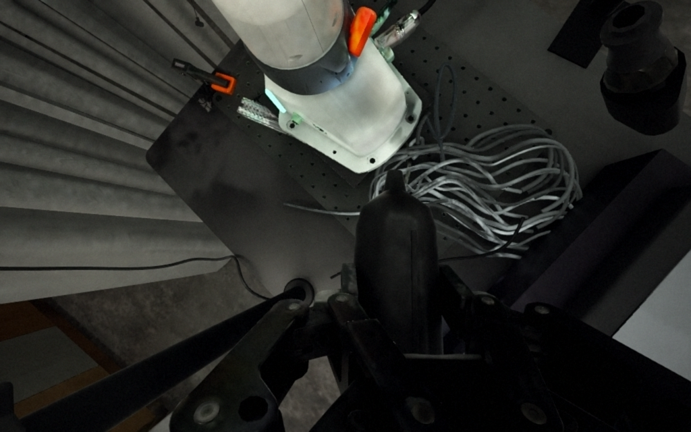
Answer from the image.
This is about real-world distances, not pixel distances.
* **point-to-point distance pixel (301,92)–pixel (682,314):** 439 mm
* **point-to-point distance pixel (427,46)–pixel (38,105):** 652 mm
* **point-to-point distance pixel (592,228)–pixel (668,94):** 319 mm
